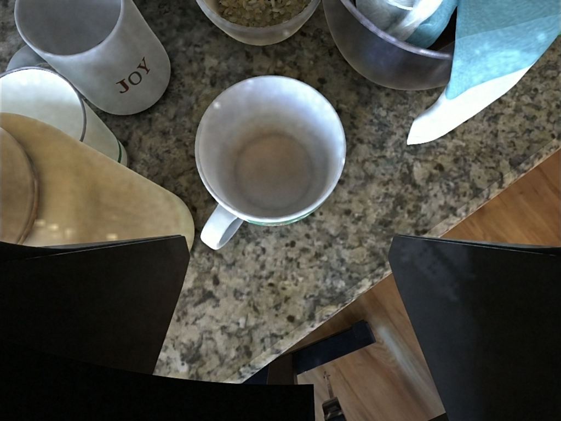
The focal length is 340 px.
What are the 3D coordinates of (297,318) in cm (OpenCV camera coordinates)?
(1.6, 10.6, 33.6)

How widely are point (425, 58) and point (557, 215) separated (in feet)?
4.382

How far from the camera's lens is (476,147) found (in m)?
0.357

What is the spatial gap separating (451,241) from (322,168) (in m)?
0.256

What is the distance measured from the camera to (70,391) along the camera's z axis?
16 mm

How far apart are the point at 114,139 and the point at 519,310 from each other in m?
0.339

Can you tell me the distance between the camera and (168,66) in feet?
1.163

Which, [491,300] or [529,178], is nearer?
[491,300]

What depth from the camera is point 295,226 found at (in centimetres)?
34.8

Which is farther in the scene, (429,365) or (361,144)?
(361,144)

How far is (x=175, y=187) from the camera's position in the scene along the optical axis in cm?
35.4

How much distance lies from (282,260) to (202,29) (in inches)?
10.57

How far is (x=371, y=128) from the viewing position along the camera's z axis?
361 millimetres

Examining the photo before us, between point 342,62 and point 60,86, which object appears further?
point 342,62

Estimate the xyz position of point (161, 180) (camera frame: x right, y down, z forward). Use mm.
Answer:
(-124, -31, 355)

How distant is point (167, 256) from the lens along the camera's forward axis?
0.337ft

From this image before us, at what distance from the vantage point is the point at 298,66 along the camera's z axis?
37.0 cm

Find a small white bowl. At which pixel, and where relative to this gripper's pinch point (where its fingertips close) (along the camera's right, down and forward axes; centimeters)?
[264,35], offset (-1.8, -17.4, 19.0)

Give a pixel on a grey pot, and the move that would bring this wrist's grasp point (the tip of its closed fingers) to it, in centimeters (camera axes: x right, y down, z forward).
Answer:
(370, 49), offset (6.7, -13.9, 14.1)
